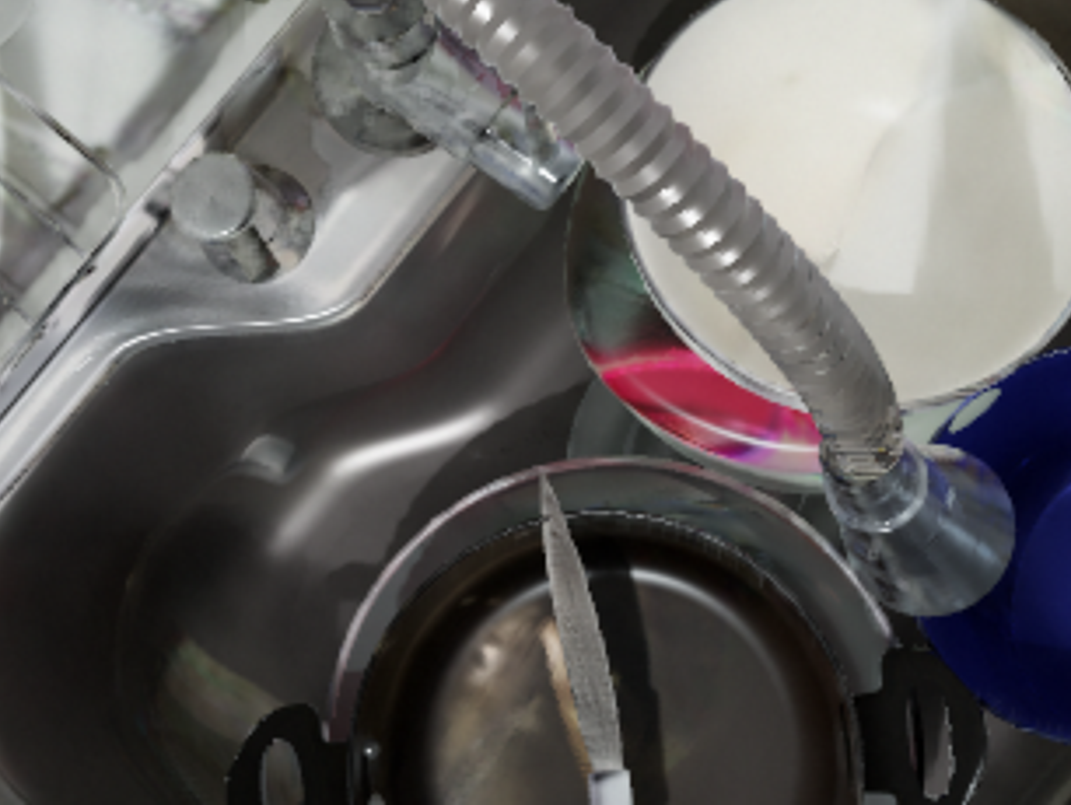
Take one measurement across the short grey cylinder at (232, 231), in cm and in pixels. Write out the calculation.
Physical size: about 3.6 cm
Endpoints: (214, 269), (266, 165)
Apparent size = sqrt((266 - 214)^2 + (269 - 165)^2) = 116 px
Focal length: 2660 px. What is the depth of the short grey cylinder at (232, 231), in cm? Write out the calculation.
Distance = focal length * physical size / apparent size = 2660 * 3.6 / 116 = 82.6 cm
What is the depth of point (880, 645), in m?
0.908
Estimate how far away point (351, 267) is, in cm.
81.5
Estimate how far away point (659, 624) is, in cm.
91.5
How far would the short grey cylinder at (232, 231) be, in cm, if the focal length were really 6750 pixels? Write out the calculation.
Distance = focal length * physical size / apparent size = 6750 * 3.6 / 116 = 209.5 cm
